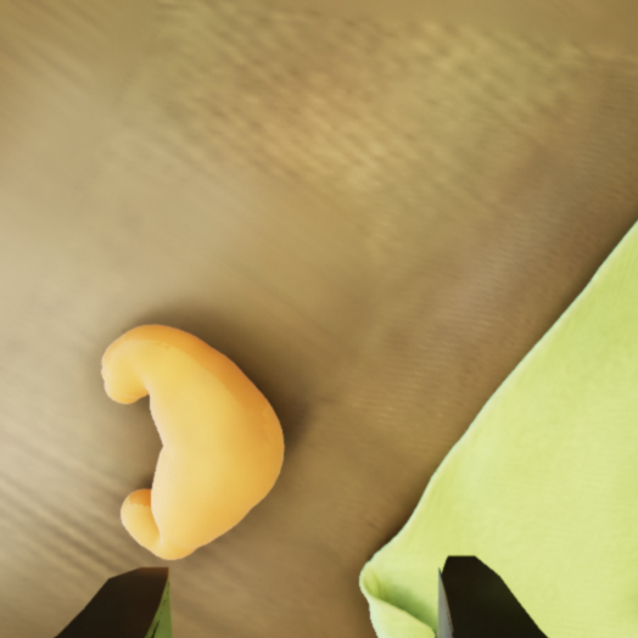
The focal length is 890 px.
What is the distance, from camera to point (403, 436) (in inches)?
9.60

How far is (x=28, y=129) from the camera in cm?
22.0

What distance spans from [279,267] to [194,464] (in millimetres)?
54

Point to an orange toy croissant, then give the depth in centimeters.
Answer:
[188,381], 21.9 centimeters

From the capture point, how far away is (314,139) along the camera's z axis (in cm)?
22.0

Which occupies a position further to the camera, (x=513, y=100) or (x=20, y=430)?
(x=20, y=430)

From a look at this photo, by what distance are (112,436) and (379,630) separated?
9.4cm

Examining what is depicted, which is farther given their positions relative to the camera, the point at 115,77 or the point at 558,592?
the point at 558,592

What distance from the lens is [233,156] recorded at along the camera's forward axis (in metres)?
0.221

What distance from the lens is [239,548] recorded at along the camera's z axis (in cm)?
25.5

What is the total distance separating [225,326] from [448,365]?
60mm

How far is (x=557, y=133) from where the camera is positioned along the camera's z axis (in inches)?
8.61

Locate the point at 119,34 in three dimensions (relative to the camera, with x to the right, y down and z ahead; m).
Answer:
(-0.047, -0.067, 0.213)

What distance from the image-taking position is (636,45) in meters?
0.212

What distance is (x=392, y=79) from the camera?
8.48 inches

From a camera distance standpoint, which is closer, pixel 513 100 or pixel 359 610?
pixel 513 100

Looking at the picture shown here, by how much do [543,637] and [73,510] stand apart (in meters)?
0.150

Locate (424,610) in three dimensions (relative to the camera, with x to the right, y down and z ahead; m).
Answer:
(0.031, 0.085, 0.257)
